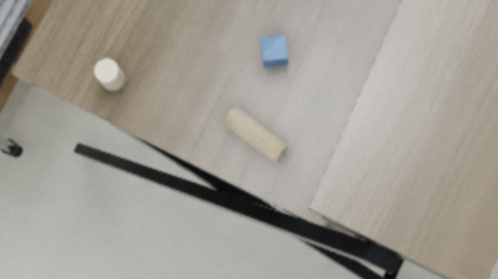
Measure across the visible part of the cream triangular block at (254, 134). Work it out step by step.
Real size ≈ 8.2 cm
Opposite edges: (227, 113), (281, 154)
Apparent size = √((281 - 227)² + (154 - 113)²) = 68 px
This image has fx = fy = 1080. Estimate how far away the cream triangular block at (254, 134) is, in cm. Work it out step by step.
Depth = focal length · real size / apparent size = 1080 · 8.2 / 68 = 130.2 cm
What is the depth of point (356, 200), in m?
1.13
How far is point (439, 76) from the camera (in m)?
1.15
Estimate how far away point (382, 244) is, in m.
1.12
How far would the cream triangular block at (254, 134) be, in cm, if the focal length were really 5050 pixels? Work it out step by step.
Depth = focal length · real size / apparent size = 5050 · 8.2 / 68 = 609.0 cm
